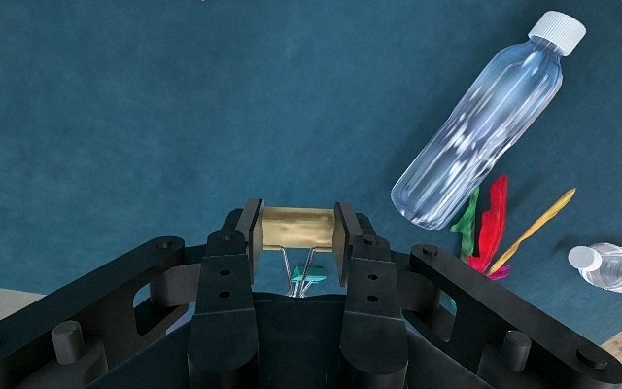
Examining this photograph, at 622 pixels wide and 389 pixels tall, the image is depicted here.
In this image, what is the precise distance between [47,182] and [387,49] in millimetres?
260

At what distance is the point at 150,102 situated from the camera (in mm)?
232

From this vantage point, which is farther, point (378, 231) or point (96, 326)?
point (378, 231)

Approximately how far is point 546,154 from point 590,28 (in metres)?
0.123

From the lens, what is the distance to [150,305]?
111mm

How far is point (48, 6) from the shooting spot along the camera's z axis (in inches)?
7.46

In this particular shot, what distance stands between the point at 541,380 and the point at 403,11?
23.5 centimetres

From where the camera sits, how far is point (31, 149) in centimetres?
23.0

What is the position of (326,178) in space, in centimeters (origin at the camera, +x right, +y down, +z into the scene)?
(1.3, -1.4, 30.8)

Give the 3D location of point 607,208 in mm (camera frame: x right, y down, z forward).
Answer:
(390, 19, 458)

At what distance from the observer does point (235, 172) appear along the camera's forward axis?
281 millimetres

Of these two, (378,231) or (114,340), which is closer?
(114,340)

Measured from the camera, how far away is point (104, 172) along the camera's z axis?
0.252 meters

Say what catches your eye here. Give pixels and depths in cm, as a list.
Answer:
- clear bottle [502, 99]: 25.1 cm
- pale yellow binder clip [284, 222]: 15.5 cm
- colourful feather shuttlecock [489, 236]: 38.7 cm

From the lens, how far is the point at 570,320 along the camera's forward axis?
2.145 feet

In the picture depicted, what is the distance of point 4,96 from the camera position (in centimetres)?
20.9

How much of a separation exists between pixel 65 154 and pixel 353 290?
241 mm

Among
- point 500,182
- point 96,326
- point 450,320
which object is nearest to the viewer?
point 96,326
